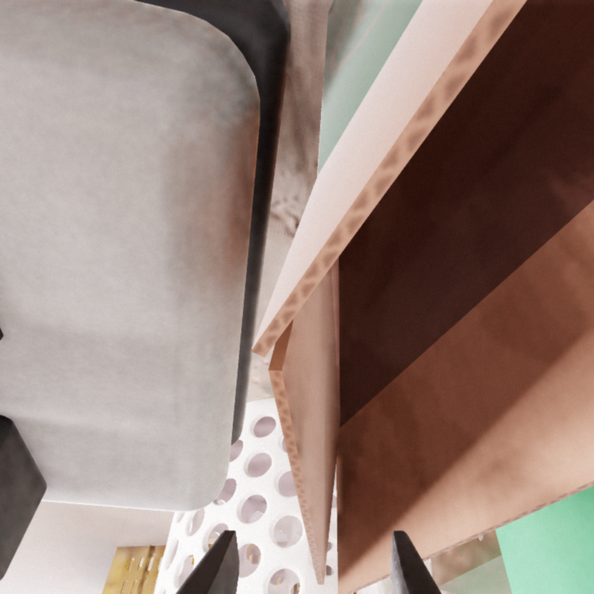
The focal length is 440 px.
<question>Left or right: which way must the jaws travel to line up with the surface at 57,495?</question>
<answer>left</answer>
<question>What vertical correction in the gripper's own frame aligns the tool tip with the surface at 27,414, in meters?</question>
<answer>0.106 meters down</answer>
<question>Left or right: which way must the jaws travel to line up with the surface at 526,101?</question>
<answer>right</answer>
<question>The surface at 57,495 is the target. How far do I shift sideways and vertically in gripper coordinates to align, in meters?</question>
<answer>0.266 meters to the left and 0.240 meters down</answer>
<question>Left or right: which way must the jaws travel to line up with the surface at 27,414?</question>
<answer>left</answer>
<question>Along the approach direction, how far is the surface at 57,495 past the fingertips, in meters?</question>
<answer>0.239 meters</answer>
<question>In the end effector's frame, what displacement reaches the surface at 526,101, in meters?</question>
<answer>0.094 meters to the right, 0.108 meters up and 0.144 meters forward</answer>
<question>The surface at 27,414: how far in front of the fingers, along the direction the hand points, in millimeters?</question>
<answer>190 millimeters</answer>
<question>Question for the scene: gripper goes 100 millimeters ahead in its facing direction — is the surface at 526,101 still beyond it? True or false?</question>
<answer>true</answer>
